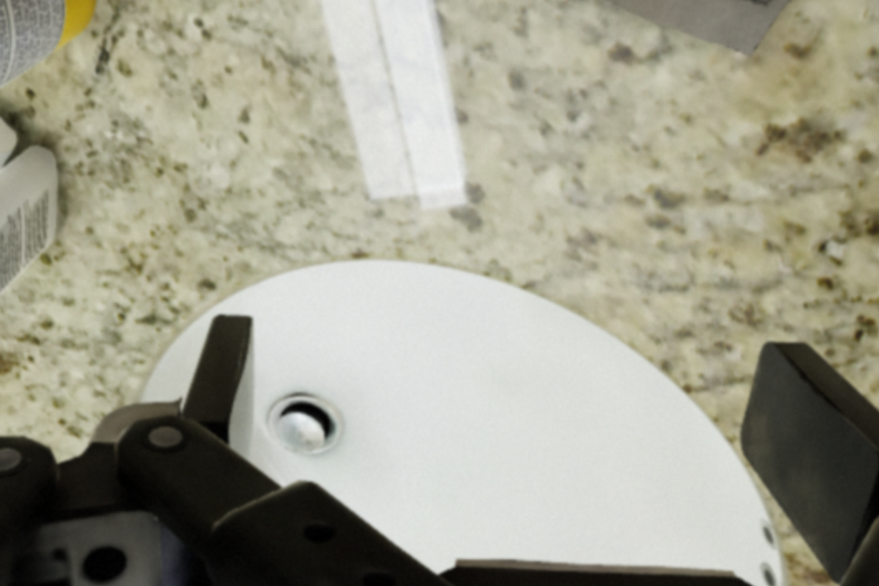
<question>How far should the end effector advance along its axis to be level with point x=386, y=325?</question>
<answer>374 mm ahead.</answer>
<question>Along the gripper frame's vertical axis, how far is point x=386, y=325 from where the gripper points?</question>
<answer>Go 166 mm down.</answer>
